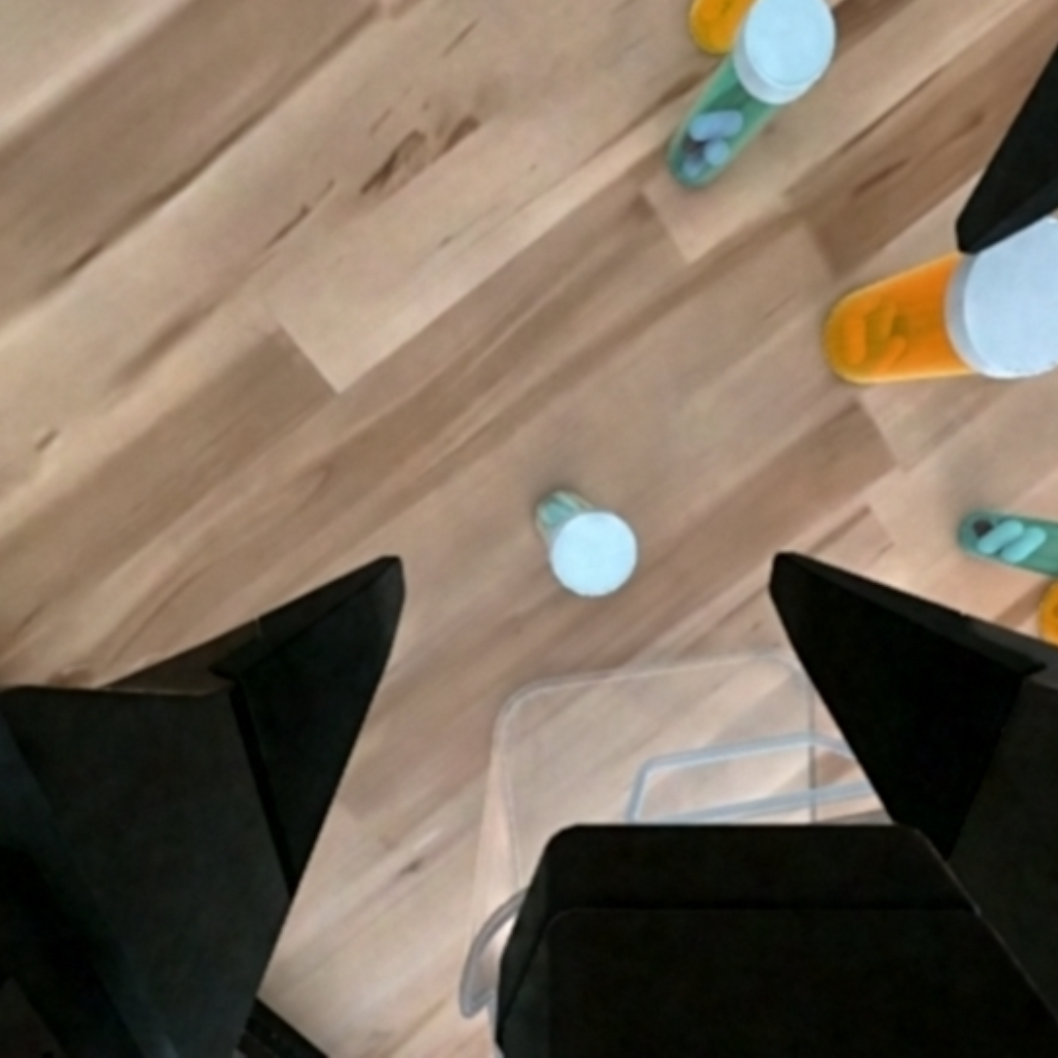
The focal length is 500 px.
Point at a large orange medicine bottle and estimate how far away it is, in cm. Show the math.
Position in the image: (868, 322)
Edges: (890, 278), (903, 379)
Size in pixels = sqrt((903 - 890)^2 + (379 - 278)^2) = 102 px
Physical size ≈ 3.7 cm
Distance = focal length * physical size / size in pixels = 500 * 3.7 / 102 = 18.1 cm
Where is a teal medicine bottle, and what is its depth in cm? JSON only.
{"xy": [1035, 538], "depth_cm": 19.9}
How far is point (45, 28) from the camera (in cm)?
16.8
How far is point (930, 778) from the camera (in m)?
0.069
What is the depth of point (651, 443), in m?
0.210
